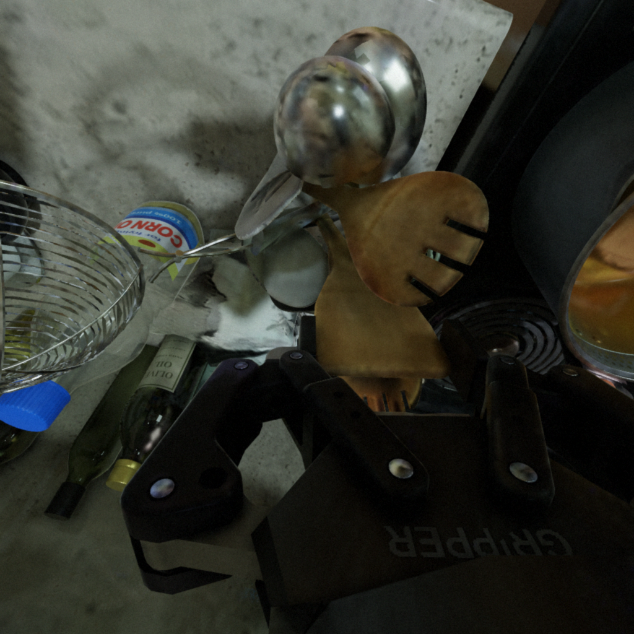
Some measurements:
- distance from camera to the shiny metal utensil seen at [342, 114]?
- 5.6 inches
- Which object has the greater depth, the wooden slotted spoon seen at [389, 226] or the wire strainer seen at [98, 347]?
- the wire strainer
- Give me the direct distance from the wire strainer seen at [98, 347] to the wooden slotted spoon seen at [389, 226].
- 7.1 inches
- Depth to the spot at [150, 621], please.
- 16.2 inches
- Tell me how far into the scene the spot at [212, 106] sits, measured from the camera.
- 13.4 inches
